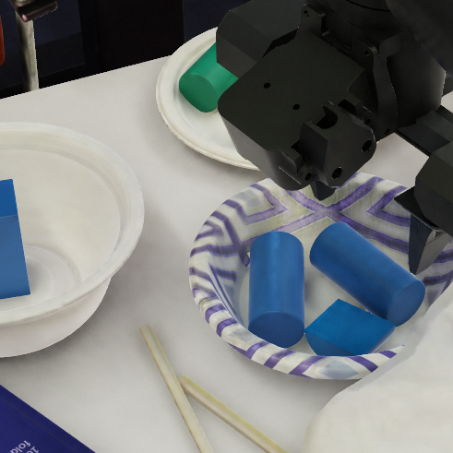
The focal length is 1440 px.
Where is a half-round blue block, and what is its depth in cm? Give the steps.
Pixel: (327, 339)
Opposite edges: (314, 320), (377, 349)
Span in the image = √((377 − 314)² + (349 − 320)²) = 69 px
Real span ≈ 3.7 cm
Depth = focal length × real span / span in the image = 1440 × 3.7 / 69 = 77.2 cm
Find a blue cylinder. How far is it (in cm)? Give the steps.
Pixel: (379, 295)
Opposite edges: (317, 236), (416, 312)
Span in the image = √((416 − 317)² + (312 − 236)²) = 125 px
Real span ≈ 6.6 cm
Depth = focal length × real span / span in the image = 1440 × 6.6 / 125 = 76.0 cm
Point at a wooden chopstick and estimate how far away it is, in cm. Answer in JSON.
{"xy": [157, 356], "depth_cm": 74.5}
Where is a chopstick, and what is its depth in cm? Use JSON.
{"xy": [209, 400], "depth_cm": 72.3}
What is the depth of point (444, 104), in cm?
89.3
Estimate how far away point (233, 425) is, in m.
0.71
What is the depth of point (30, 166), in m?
0.80
